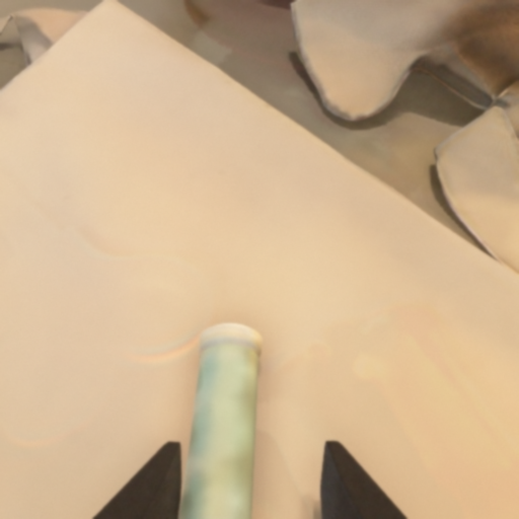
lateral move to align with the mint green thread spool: 0.5 centimeters left.
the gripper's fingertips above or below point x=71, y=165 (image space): Below.
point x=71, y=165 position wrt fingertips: 7.7 centimeters left, then 4.6 centimeters up, then 11.5 centimeters forward.
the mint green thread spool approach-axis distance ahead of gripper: 1.2 centimeters.
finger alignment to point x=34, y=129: 9.9 centimeters left, then 5.8 centimeters up.
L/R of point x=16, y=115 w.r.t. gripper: Left.
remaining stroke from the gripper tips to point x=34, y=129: 13.5 centimeters.
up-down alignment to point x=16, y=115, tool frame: 6.4 centimeters up.
